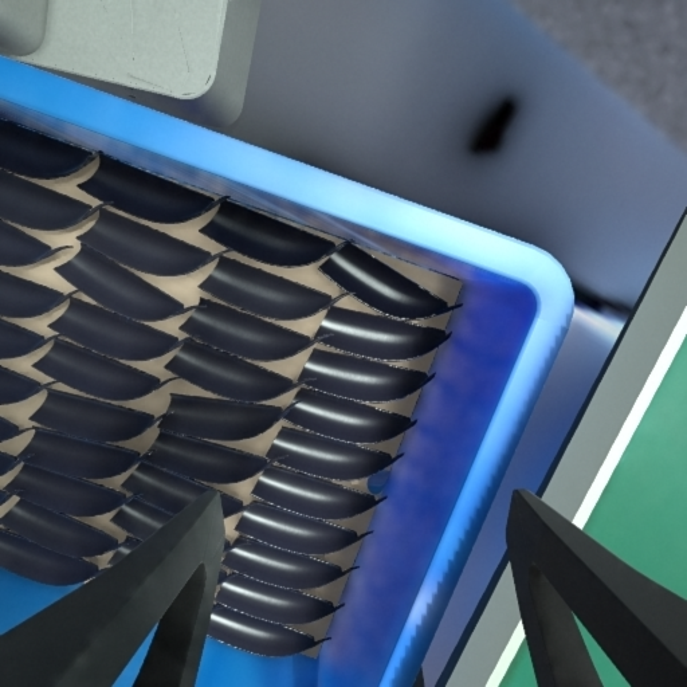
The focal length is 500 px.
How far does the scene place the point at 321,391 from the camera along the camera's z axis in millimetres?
397

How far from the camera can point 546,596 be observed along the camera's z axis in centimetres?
9.4

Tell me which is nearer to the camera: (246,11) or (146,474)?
(146,474)

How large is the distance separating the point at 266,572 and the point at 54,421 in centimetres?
22.0

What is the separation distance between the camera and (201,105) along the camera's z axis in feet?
2.758

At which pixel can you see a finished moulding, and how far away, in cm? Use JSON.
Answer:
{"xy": [283, 569], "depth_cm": 44.0}

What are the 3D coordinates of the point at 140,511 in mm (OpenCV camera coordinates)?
(-177, 147, 436)

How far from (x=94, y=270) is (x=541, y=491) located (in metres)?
0.360

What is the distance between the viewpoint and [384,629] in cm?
31.0

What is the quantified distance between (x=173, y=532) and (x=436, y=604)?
231 mm

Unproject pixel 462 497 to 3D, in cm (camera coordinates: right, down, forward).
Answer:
(6.3, 8.1, 26.4)

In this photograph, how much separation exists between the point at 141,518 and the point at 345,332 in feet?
0.796

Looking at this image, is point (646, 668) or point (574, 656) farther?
point (574, 656)

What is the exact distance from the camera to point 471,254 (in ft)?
0.792

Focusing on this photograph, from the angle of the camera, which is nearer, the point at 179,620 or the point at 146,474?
the point at 179,620

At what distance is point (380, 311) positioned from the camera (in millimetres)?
384

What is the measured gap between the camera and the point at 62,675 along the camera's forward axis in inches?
2.19

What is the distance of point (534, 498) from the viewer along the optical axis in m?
0.100
